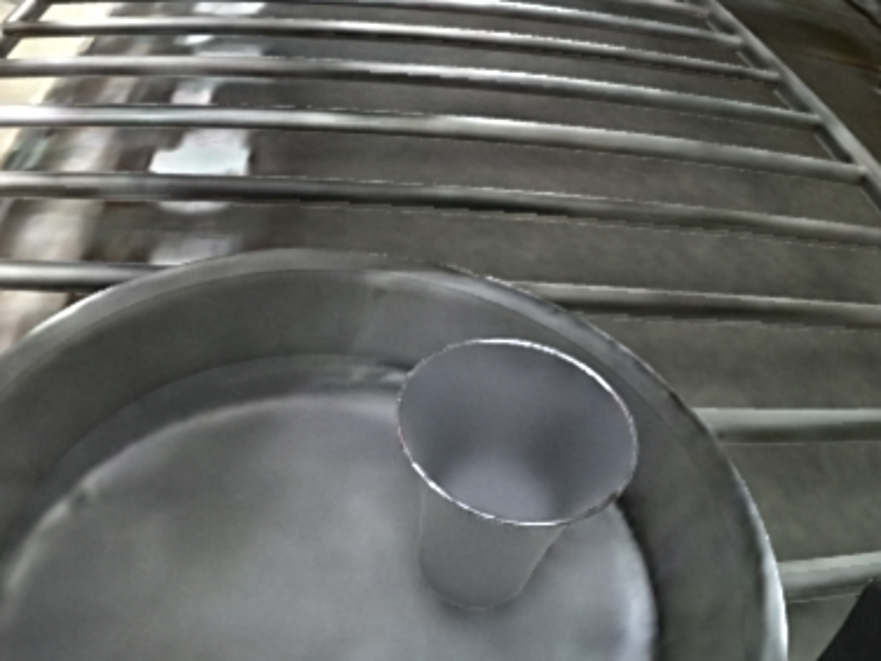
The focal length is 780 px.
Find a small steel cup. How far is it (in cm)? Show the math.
Pixel: (533, 413)
Opposite edges: (419, 523), (585, 365)
Apparent span = √((585 − 419)² + (523 − 365)²) = 229 px
True span ≈ 6.4 cm
Depth = focal length × true span / apparent span = 780 × 6.4 / 229 = 21.8 cm
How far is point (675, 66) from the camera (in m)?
0.582
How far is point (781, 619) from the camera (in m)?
0.186
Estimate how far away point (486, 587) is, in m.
0.212
